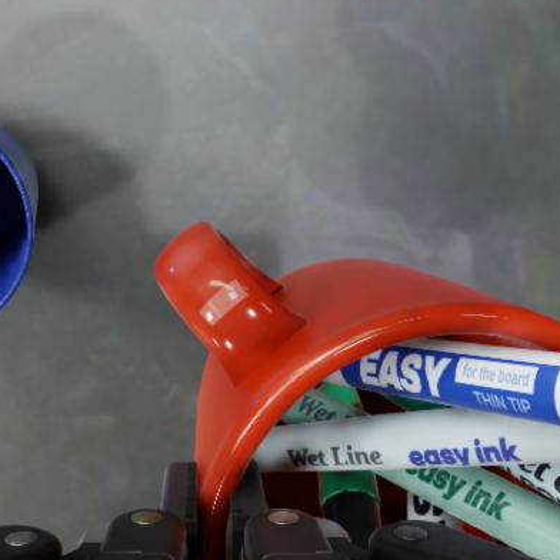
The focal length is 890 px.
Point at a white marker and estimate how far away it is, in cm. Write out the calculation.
Position in the image: (489, 380)
Endpoints: (535, 421), (546, 351)
Span in pixels = sqrt((546 - 535)^2 + (421 - 351)^2) = 71 px
True span ≈ 1.2 cm
Distance from the camera = focal length * true span / span in pixels = 890 * 1.2 / 71 = 15.0 cm
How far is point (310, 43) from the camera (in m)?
0.381
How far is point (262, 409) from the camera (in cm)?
15.4
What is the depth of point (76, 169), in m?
0.382
